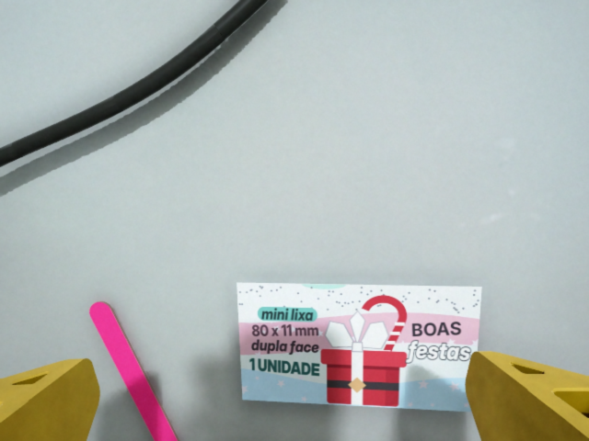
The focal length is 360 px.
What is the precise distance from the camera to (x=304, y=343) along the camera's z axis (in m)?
0.138

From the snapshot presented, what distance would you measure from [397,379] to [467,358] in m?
0.027

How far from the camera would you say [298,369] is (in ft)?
0.460

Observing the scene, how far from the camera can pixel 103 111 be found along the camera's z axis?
122 mm

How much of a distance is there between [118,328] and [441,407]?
0.132m

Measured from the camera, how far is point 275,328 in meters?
0.138

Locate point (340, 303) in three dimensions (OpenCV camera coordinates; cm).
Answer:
(1.7, 3.1, 13.4)

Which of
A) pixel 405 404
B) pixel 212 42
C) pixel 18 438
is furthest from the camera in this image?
pixel 405 404

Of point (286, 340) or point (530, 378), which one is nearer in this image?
point (530, 378)

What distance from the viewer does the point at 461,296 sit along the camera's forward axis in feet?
0.422

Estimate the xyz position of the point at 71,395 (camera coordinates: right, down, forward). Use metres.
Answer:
(-0.051, 0.040, 0.081)

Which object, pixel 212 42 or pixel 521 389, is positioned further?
pixel 212 42

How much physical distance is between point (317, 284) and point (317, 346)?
2.5 cm

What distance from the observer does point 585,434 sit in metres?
0.056

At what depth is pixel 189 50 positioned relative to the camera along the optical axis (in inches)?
4.58

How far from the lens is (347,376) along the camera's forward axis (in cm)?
13.9

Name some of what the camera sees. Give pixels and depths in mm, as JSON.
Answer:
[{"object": "card", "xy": [276, 330], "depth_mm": 139}, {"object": "pink stick", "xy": [145, 401], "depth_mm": 151}, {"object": "black glue gun cord", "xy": [130, 94], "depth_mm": 120}]

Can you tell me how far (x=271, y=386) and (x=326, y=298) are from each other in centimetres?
4.4
